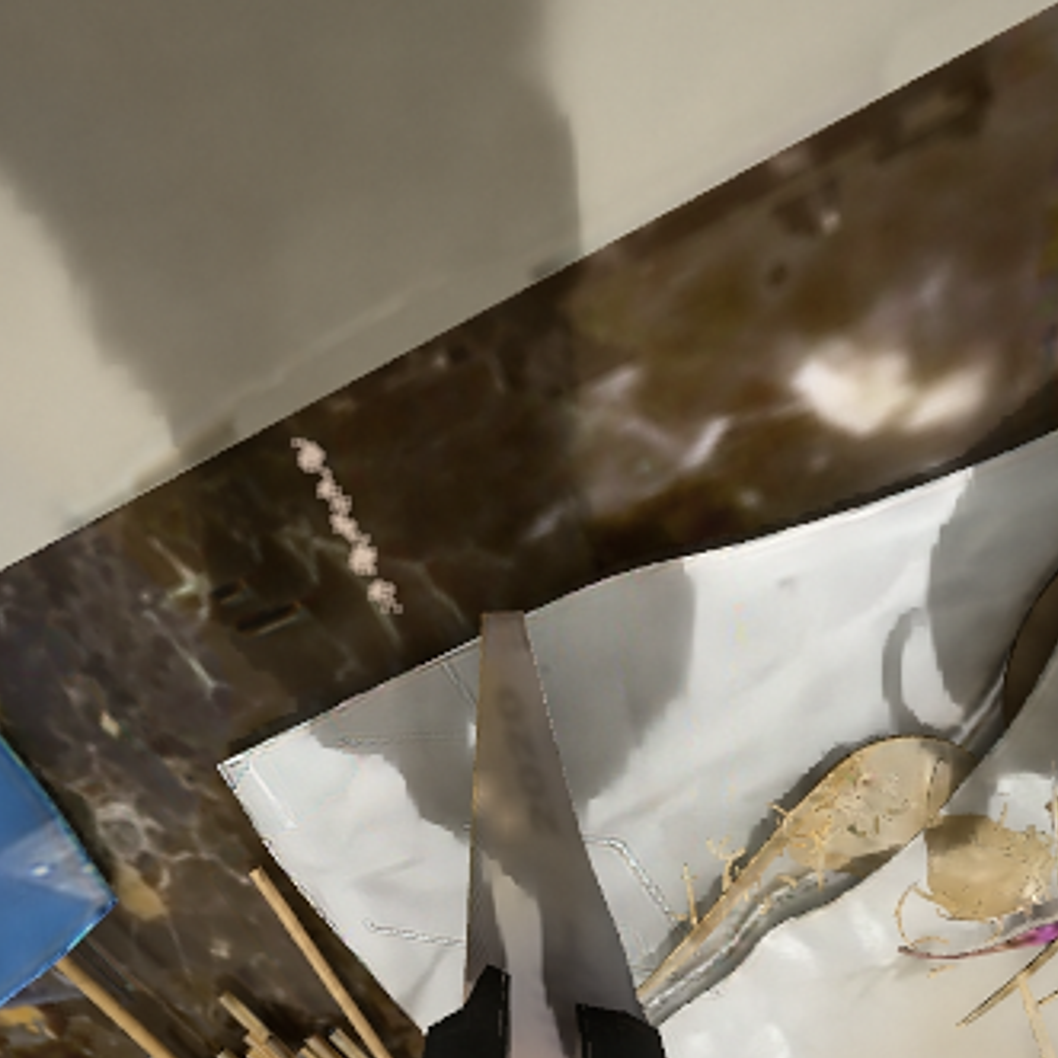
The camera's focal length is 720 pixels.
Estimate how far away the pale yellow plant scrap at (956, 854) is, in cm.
14.4
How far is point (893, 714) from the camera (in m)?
0.136
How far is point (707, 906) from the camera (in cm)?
15.9
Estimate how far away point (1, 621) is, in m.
0.173
